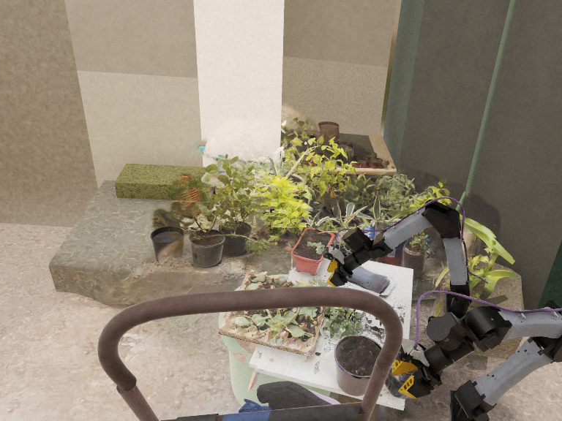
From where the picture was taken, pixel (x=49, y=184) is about 9 ft away.
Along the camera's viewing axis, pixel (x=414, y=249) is 7 ft out.
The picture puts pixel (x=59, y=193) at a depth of 9 ft.
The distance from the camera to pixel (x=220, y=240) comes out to 7 ft.
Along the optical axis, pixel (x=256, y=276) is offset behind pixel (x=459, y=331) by 2 ft.
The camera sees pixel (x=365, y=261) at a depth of 5 ft.
